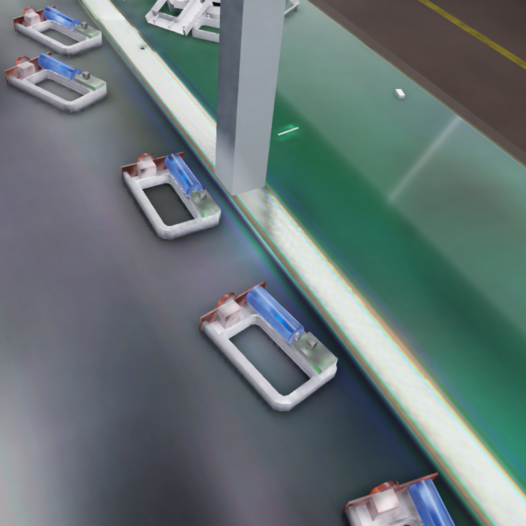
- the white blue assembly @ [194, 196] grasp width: 2.4 in
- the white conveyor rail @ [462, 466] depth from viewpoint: 15.4 in
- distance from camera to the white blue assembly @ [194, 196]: 20.9 in
